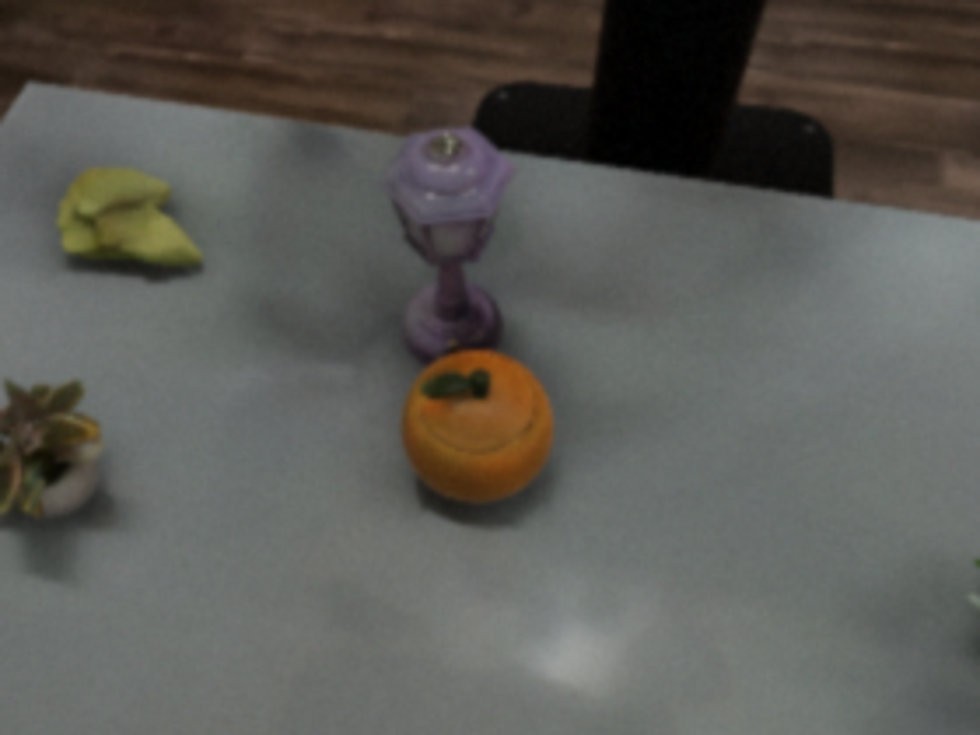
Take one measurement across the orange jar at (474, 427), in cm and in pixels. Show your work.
Physical size ~ 9.7 cm
Edge pixels: (399, 427), (552, 427)
Apparent size = 552 - 399 = 153 px
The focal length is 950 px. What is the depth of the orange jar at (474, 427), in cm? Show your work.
Distance from the camera = focal length * physical size / apparent size = 950 * 9.7 / 153 = 60.2 cm
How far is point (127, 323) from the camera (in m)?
0.734
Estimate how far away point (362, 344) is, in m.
0.707
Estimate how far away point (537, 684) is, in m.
0.566
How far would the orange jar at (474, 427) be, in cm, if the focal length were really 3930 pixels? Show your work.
Distance from the camera = focal length * physical size / apparent size = 3930 * 9.7 / 153 = 249.2 cm
